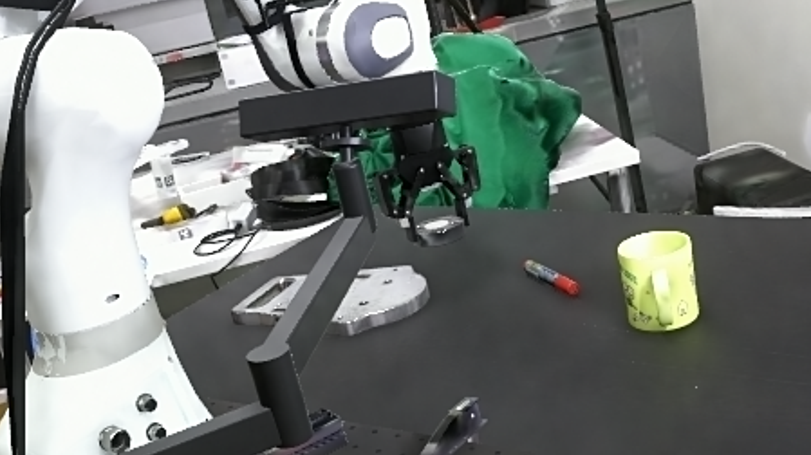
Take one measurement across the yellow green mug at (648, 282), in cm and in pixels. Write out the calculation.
Actual span ~ 8.3 cm
Opposite edges: (623, 287), (693, 275)
Span in pixels = sqrt((693 - 623)**2 + (287 - 275)**2) = 71 px
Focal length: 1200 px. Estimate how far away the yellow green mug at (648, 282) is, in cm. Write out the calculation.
Distance from the camera = focal length * actual span / span in pixels = 1200 * 8.3 / 71 = 140.3 cm
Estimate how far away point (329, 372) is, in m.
1.50
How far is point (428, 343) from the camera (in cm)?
151.7
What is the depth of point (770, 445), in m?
1.15
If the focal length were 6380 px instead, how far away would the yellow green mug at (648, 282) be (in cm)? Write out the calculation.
Distance from the camera = focal length * actual span / span in pixels = 6380 * 8.3 / 71 = 745.8 cm
